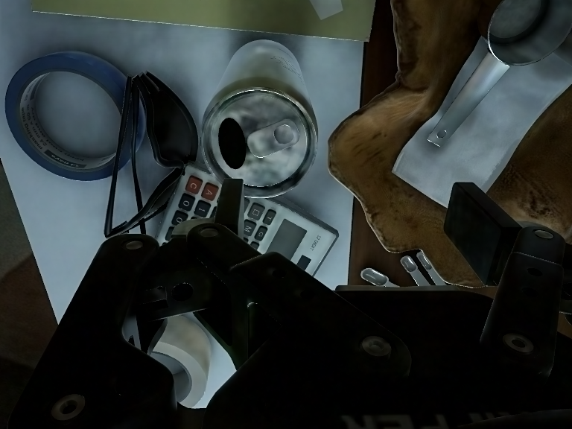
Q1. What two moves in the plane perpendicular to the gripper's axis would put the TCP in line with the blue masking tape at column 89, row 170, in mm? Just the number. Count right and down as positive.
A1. [-168, 56]

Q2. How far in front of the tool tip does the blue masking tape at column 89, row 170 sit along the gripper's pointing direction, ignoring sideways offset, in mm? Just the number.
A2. 167

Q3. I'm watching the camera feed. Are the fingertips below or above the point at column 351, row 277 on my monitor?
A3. above

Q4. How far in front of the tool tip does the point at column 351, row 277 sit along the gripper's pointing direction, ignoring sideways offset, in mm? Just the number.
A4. 188

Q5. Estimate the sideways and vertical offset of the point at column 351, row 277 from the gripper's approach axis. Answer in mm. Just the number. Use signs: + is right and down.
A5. [51, 181]

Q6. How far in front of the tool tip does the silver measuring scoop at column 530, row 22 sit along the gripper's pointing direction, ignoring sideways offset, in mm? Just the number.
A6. 162

